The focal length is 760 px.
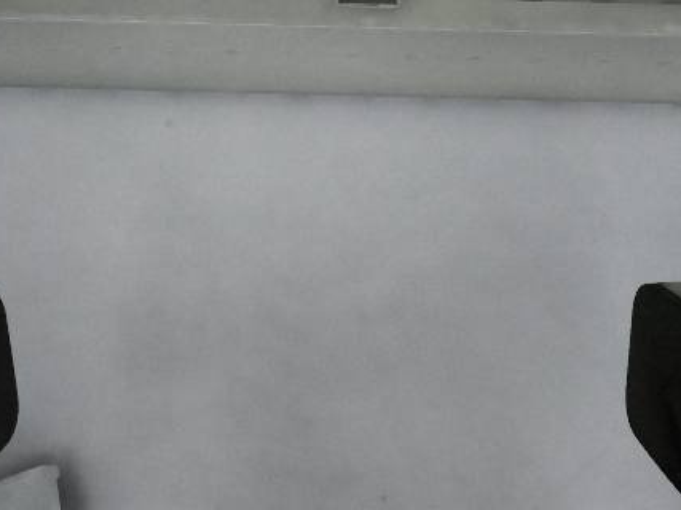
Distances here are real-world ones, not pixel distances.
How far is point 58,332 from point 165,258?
45 mm

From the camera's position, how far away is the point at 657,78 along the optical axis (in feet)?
0.91

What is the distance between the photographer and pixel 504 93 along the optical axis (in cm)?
29.2

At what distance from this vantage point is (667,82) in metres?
0.28

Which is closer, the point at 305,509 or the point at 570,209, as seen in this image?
the point at 305,509

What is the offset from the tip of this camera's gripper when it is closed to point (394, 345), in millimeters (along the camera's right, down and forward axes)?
(21, 23, 151)

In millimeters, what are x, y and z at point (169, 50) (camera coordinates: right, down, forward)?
(-61, -74, 275)

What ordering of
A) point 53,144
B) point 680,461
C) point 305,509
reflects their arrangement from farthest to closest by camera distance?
1. point 53,144
2. point 305,509
3. point 680,461

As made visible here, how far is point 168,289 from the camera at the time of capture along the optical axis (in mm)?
277

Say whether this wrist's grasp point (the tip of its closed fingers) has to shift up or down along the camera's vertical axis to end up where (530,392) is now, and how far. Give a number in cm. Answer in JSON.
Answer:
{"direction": "down", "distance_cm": 3.9}

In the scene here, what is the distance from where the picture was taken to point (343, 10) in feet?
0.85

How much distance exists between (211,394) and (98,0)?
0.14m

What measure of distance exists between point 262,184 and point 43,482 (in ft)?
0.41

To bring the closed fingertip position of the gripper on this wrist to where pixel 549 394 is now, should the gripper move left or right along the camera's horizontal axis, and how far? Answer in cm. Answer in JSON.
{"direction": "right", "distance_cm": 7.4}

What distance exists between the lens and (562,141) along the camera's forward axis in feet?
0.95

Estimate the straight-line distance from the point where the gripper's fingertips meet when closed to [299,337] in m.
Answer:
0.15

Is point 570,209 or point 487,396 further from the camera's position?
point 570,209

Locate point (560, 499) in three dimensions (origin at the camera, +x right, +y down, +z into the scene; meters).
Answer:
(0.073, 0.082, 0.250)

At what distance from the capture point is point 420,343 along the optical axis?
0.27 metres

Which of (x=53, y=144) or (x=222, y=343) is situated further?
(x=53, y=144)

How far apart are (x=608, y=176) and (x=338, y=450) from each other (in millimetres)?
144

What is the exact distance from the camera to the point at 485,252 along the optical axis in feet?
0.91

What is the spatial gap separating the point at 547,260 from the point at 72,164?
18.4 centimetres

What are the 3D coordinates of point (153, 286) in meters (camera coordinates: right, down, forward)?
(-0.068, 0.011, 0.278)

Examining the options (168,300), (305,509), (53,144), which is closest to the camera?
(305,509)

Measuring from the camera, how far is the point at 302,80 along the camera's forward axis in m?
0.29

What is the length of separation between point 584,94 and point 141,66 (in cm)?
16.9
